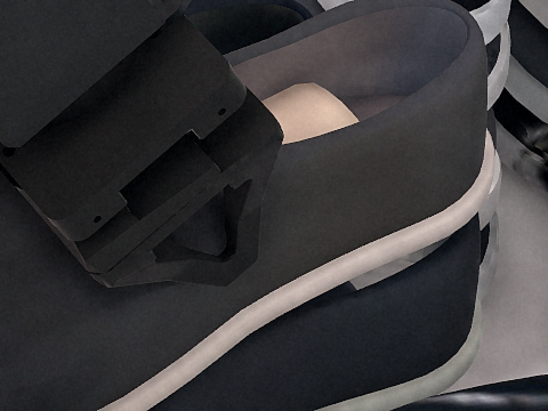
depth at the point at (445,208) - 36.1 inches
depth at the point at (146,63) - 31.1 inches
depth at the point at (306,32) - 35.8 inches
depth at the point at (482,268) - 46.3 inches
